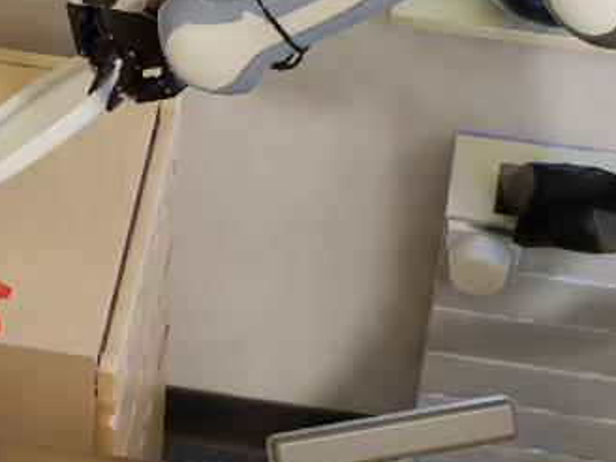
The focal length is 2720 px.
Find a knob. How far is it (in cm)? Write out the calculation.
Pixel: (479, 263)
Edges: (479, 234), (479, 294)
Size in pixels = 294 - 234 = 60 px
True size ≈ 6.5 cm
Depth = focal length * true size / size in pixels = 2720 * 6.5 / 60 = 294.7 cm
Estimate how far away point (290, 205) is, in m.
3.093
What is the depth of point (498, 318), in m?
2.982
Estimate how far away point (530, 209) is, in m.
2.834
